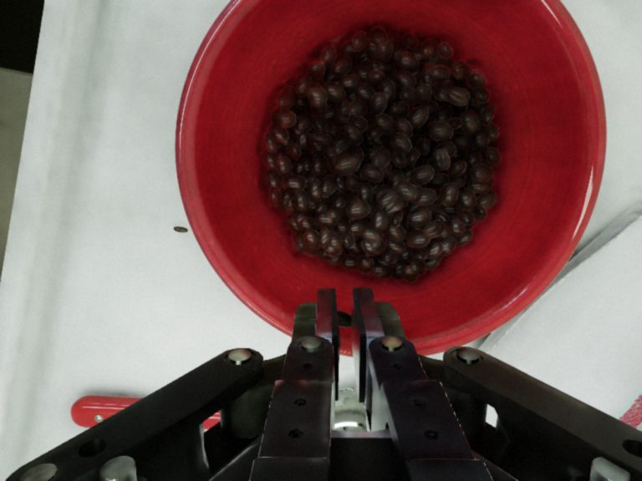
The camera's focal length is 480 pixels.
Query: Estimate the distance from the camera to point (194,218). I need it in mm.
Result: 187mm
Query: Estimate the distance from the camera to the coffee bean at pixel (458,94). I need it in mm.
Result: 206mm
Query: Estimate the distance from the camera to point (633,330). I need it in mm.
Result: 244mm
